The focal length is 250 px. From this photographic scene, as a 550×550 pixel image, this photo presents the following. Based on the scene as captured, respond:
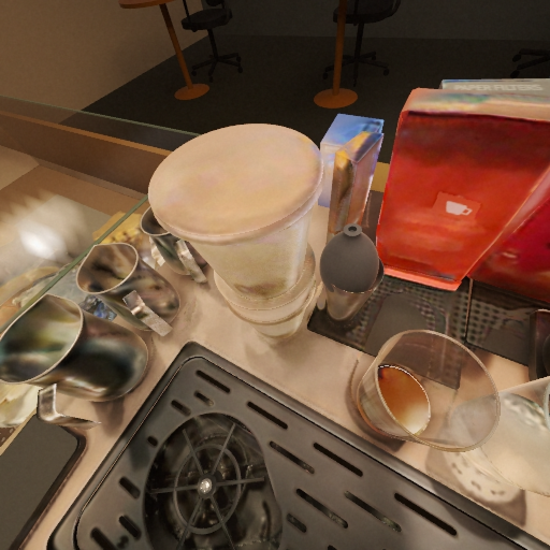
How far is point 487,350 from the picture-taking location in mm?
247

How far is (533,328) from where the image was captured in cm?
24.4

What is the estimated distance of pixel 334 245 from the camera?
0.188 meters

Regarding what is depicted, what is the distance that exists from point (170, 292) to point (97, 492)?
19.1cm

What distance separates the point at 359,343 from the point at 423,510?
0.444ft

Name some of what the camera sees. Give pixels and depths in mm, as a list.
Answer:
- red coffee bag (420, 239): 251 mm
- grey rubber air blower (356, 251): 179 mm
- tall container (236, 205): 108 mm
- black mat (489, 312): 265 mm
- stainless steel milk pitcher (41, 356): 232 mm
- small slim package (351, 198): 246 mm

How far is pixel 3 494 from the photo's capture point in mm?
221

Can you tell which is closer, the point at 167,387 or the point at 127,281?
the point at 127,281

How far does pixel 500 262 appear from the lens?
0.250m

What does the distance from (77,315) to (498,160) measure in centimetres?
39.2

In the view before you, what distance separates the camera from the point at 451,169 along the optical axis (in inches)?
7.75

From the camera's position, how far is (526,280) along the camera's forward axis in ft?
0.825

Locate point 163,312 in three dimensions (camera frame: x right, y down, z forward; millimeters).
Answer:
(-128, 43, 283)

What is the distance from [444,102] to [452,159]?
42 mm

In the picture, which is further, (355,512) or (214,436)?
(214,436)

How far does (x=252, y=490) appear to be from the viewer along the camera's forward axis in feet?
0.751

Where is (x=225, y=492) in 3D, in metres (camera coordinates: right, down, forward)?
(-0.047, 0.204, 0.230)
